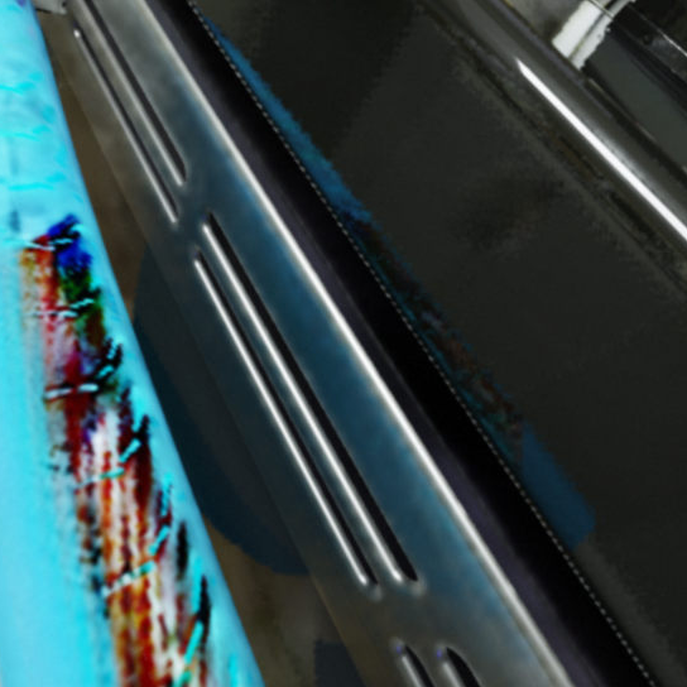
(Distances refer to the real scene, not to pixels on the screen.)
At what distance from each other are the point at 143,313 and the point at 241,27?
14.4 cm

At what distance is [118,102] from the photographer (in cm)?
15.7

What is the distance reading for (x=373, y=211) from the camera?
0.070 metres

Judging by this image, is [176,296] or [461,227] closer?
[461,227]

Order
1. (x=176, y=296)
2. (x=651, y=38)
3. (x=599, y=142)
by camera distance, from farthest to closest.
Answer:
(x=651, y=38) → (x=176, y=296) → (x=599, y=142)

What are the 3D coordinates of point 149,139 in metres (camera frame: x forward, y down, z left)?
(0.129, -0.066, 0.063)

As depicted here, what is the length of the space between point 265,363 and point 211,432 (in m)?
0.071

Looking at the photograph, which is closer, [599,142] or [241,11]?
[599,142]

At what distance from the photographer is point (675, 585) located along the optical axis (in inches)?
2.02

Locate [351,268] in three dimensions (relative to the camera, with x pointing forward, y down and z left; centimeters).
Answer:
(9.6, -1.8, -0.2)

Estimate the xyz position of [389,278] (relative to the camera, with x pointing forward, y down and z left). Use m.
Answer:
(0.071, -0.011, -0.008)

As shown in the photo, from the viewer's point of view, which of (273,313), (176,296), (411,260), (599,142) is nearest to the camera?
(599,142)

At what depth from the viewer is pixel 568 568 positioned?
3.17 inches

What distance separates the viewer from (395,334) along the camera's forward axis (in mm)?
91

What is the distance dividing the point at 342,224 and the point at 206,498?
0.528ft

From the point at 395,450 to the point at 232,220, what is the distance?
0.069 metres

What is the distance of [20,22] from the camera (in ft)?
0.322

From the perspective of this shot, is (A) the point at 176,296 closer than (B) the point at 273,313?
No

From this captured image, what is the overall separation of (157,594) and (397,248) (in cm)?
6.1

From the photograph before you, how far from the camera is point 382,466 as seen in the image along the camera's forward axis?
0.085m

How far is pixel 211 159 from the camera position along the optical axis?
10.4cm

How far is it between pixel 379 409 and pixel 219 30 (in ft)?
0.291

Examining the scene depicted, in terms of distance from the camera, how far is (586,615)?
0.077 metres
